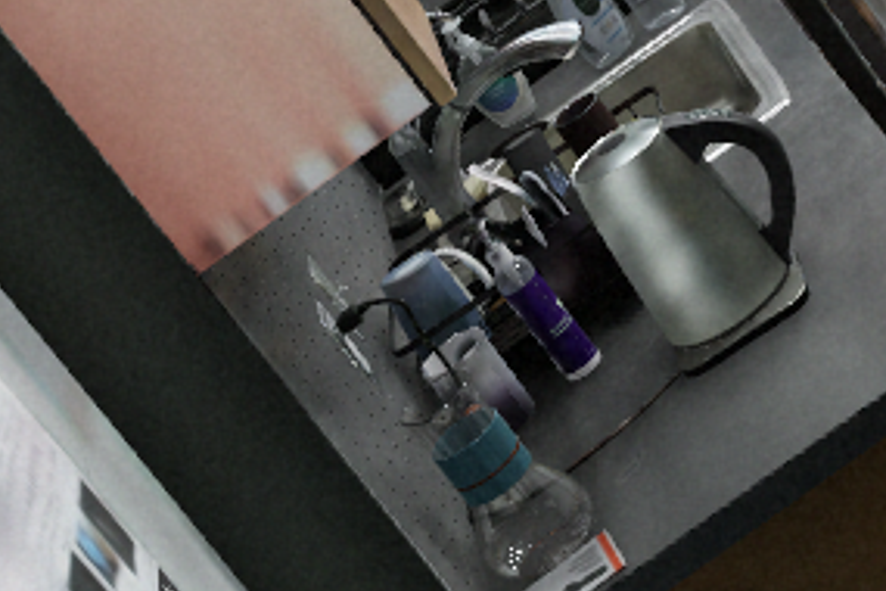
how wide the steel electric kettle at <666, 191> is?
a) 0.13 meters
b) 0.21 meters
b)
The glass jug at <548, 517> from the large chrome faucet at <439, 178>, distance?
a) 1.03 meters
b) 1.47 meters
a)
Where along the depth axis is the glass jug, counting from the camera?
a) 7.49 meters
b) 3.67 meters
b)
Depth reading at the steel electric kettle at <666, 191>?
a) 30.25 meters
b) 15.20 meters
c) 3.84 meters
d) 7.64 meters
c)
